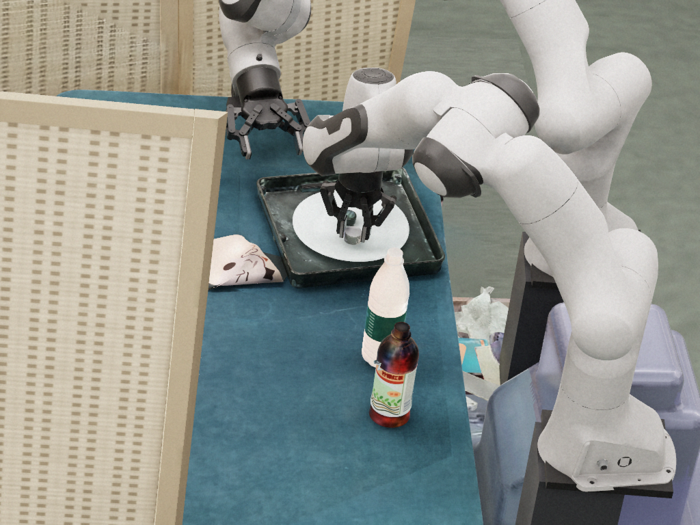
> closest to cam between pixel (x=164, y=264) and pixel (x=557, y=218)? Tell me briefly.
Of pixel (x=557, y=218) and pixel (x=164, y=264), the one nearer the lens is pixel (x=164, y=264).
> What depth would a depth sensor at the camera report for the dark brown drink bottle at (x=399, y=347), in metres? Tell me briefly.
The camera sees the dark brown drink bottle at (x=399, y=347) at a depth of 4.07 m.
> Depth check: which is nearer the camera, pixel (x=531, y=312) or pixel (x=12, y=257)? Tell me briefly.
From the camera's viewpoint, the closer of pixel (x=531, y=312) and pixel (x=12, y=257) is pixel (x=12, y=257).
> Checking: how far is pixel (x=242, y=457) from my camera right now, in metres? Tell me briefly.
Pixel (x=242, y=457) lies at roughly 4.07 m from the camera.
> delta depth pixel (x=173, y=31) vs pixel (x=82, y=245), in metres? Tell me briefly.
The extra depth of pixel (x=173, y=31) over pixel (x=82, y=245) is 1.68 m.
